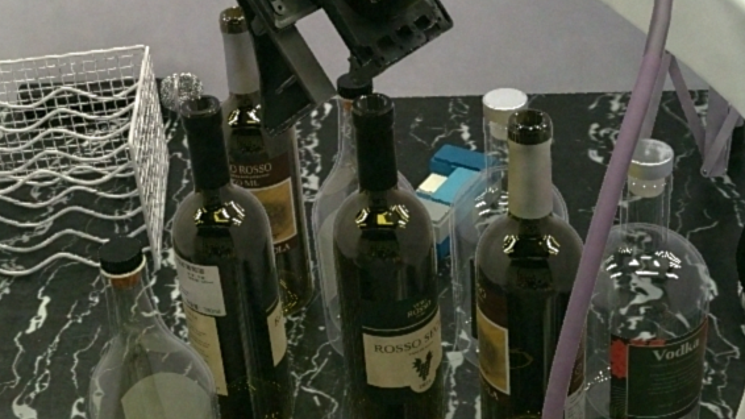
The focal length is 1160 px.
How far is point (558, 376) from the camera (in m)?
0.40
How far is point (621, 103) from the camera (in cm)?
130.1
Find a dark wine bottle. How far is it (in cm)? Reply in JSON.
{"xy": [233, 285], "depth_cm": 84.8}
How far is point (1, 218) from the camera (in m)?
1.22
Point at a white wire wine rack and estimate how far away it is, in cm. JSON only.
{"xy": [148, 79], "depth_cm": 122.1}
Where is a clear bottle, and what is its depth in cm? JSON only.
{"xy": [142, 384], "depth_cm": 76.0}
